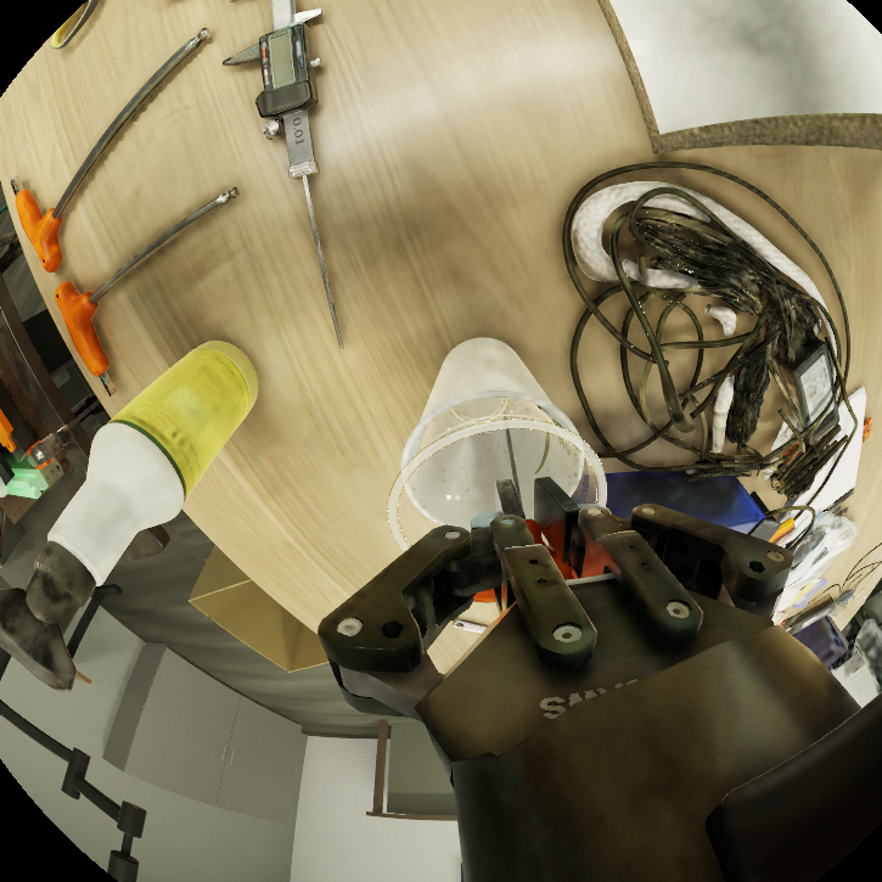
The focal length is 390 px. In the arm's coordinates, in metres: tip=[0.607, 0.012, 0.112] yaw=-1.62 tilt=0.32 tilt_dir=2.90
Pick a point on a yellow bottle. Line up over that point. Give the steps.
Yellow bottle: at (152, 427)
Going straight down, the gripper lands at: (501, 392)
Offset right in the image ≈ -0.192 m
Offset up in the image ≈ 0.033 m, after correcting for the viewing angle (in raw pixels, the point is below the landing spot)
Image right, in the arm's axes = (cos(yaw), sin(yaw)) = (cos(-1.62), sin(-1.62)) = (-0.049, -0.999)
Image up, in the arm's axes = (-sin(yaw), cos(yaw)) = (0.999, -0.049)
Move = offset right × image right + offset up × image up = -0.192 × (-0.049, -0.999) + 0.033 × (0.999, -0.049) = (0.042, 0.190) m
Goal = tip + move = (0.607, 0.012) + (0.042, 0.190) = (0.649, 0.202) m
Length of the move = √(0.042² + 0.190²) = 0.195 m
Already lined up (within 0.02 m)? 0.195 ≥ 0.02, so no
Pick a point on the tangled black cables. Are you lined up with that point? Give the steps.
Tangled black cables: at (792, 313)
Going straight down, the gripper lands at: (501, 392)
Offset right in the image ≈ 0.230 m
Offset up in the image ≈ 0.069 m
Image right, in the arm's axes = (cos(yaw), sin(yaw)) = (cos(-1.62), sin(-1.62)) = (-0.049, -0.999)
Image up, in the arm's axes = (-sin(yaw), cos(yaw)) = (0.999, -0.049)
Move = offset right × image right + offset up × image up = 0.230 × (-0.049, -0.999) + 0.069 × (0.999, -0.049) = (0.058, -0.233) m
Goal = tip + move = (0.607, 0.012) + (0.058, -0.233) = (0.665, -0.221) m
Length of the move = √(0.058² + (-0.233)²) = 0.240 m
Lined up (within 0.02 m)? 0.240 ≥ 0.02, so no
